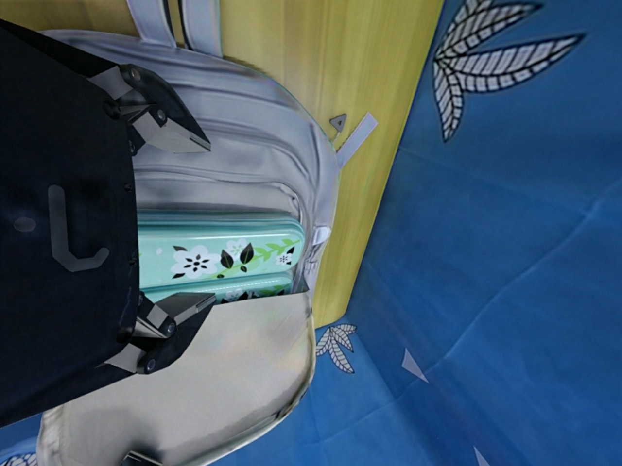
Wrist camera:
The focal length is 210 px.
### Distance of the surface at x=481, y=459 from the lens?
282 millimetres.

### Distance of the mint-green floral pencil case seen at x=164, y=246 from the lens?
189 millimetres.

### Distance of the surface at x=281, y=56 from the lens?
202 millimetres.

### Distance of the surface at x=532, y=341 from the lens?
215 millimetres.

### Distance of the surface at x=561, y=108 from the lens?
170 millimetres.

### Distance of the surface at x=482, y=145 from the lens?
222 millimetres.

